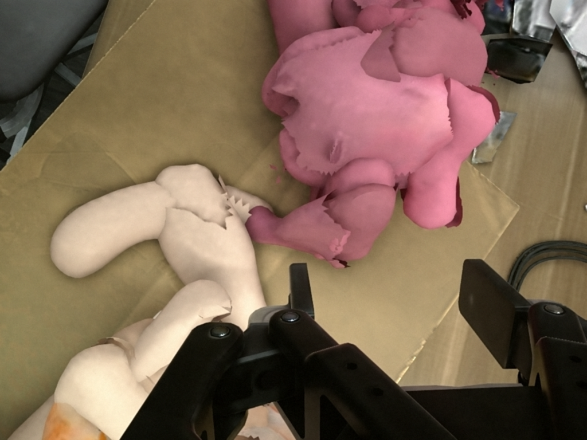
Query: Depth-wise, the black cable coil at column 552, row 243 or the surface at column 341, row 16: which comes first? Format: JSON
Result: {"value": "surface at column 341, row 16"}
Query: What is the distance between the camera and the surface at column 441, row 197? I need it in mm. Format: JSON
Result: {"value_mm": 298}
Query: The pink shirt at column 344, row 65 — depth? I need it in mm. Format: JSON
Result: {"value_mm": 279}
